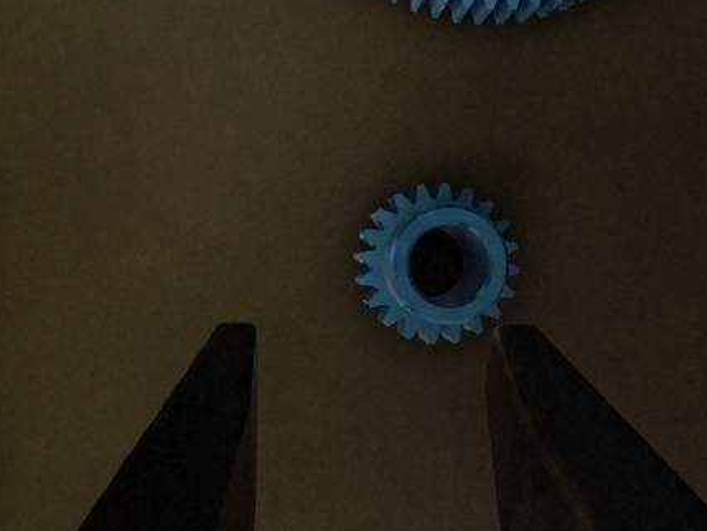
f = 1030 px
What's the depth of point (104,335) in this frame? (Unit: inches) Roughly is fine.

6 inches

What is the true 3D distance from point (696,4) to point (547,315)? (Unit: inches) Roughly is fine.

2 inches

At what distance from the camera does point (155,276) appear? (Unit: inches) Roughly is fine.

6 inches

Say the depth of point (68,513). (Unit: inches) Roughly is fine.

6 inches

